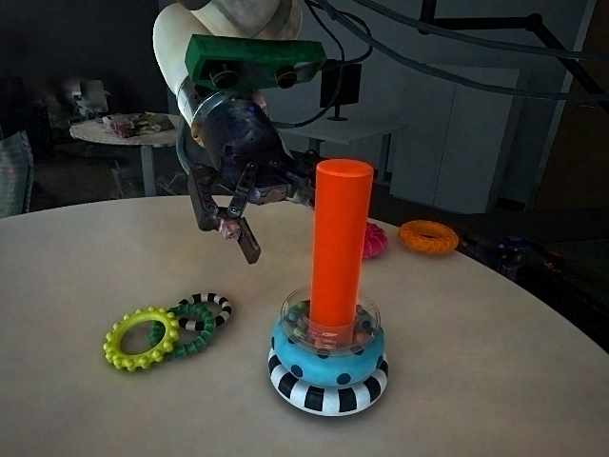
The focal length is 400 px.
Query: distance camera the yellow green ring at pixel x=170, y=338
Report lengths in millimetres. Reply in plain English.
Result: Close to 364 millimeters.
Query: Tell me the distance from the viewpoint to the clear transparent ring at pixel x=368, y=315. Report lengths in millimetres. Reply in plain English.
Result: Its depth is about 317 millimeters.
Query: Between the dark green ring at pixel x=207, y=331 and the orange upright post at pixel x=328, y=268, what's closest to the camera? Reply in plain English.
Result: The orange upright post is in front.
